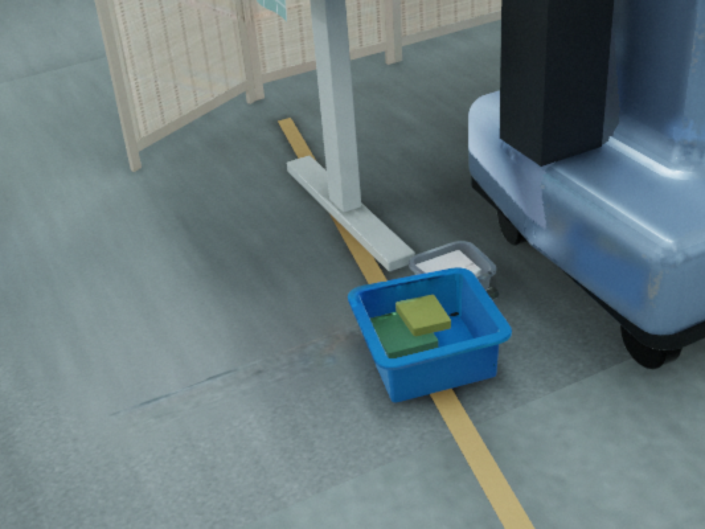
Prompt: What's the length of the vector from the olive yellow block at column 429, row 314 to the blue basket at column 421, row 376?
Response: distance from the olive yellow block at column 429, row 314 to the blue basket at column 421, row 376 is roughly 0.15 meters

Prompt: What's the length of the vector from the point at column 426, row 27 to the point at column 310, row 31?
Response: distance from the point at column 426, row 27 to the point at column 310, row 31 is roughly 0.41 meters

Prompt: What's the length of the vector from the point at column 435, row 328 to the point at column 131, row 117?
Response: distance from the point at column 435, row 328 to the point at column 131, row 117 is roughly 1.15 meters

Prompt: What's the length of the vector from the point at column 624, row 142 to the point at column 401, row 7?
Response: distance from the point at column 624, row 142 to the point at column 401, row 7 is roughly 1.37 meters

